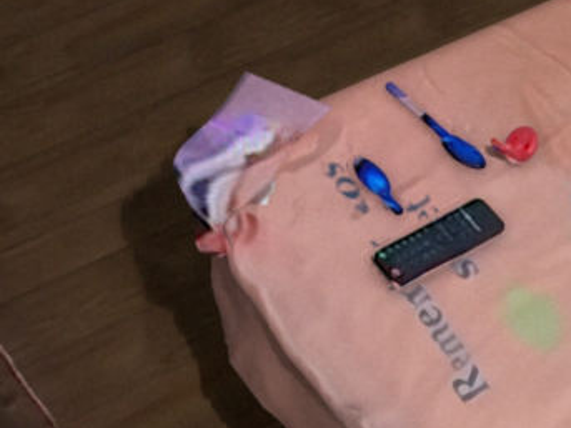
The black remote control, length end to end? Tell me briefly.
Answer: It's about 0.17 m long.
What's the camera depth reading for the black remote control? Tell me briefly.
Answer: Looks like 2.39 m.
